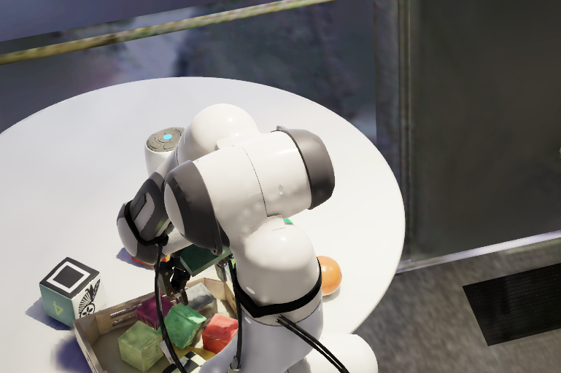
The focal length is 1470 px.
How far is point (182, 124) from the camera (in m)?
3.011
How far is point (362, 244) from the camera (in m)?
2.748
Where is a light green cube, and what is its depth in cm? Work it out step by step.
Location: (143, 348)
Endpoints: (126, 330), (155, 362)
Span in pixels = √((155 - 126)² + (362 - 330)²) = 43 px
Actual span ≈ 7.4 cm
Depth = focal length × actual span / span in pixels = 1470 × 7.4 / 43 = 253.0 cm
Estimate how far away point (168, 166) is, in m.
2.020
